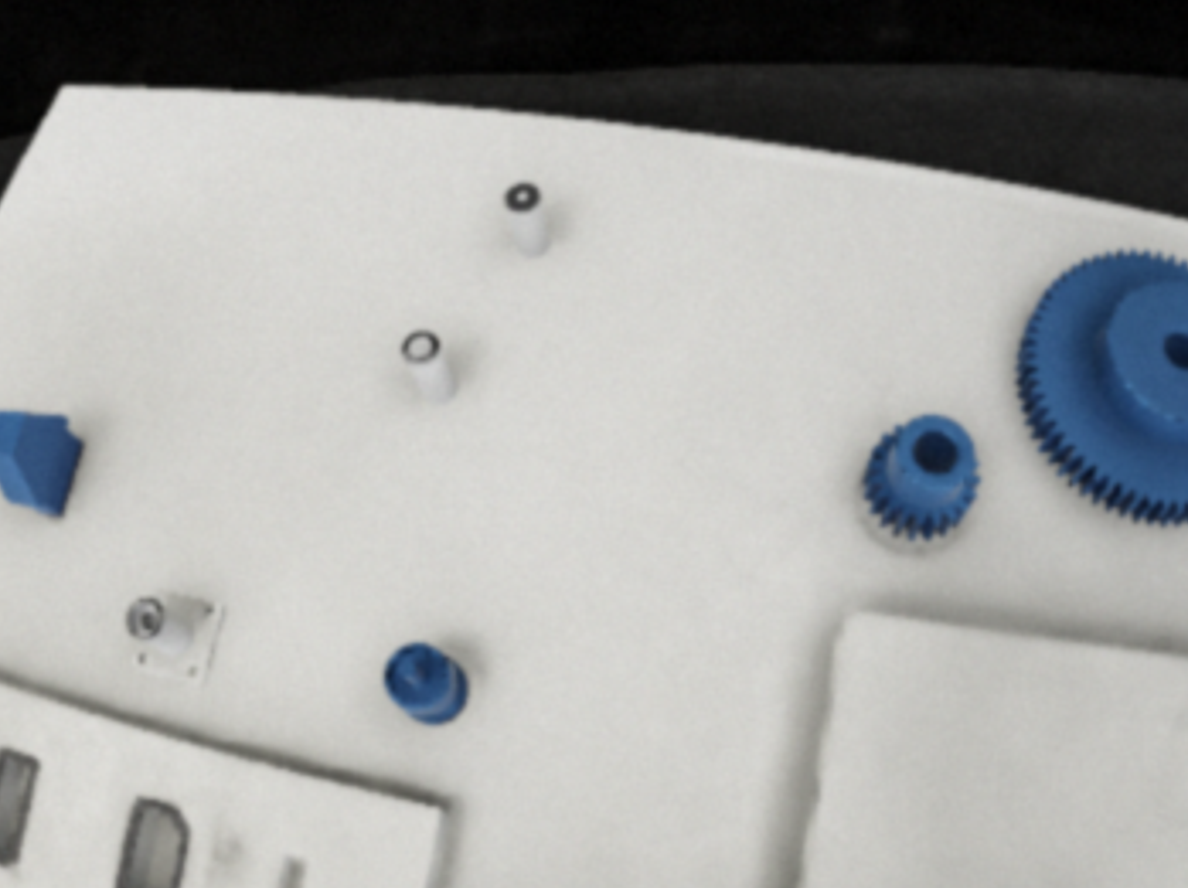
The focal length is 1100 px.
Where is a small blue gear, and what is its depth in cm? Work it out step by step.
Pixel: (917, 481)
Edge pixels: (920, 415), (920, 534)
Span in pixels = 534 - 415 = 119 px
Actual span ≈ 2.3 cm
Distance from the camera = focal length × actual span / span in pixels = 1100 × 2.3 / 119 = 21.3 cm
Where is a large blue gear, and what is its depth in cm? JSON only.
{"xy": [1138, 437], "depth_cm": 21.3}
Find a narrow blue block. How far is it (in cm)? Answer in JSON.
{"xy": [22, 474], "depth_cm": 19.7}
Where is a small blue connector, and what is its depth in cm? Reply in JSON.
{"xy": [434, 695], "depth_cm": 19.0}
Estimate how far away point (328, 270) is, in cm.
23.9
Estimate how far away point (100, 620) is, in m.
0.207
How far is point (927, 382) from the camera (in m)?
0.229
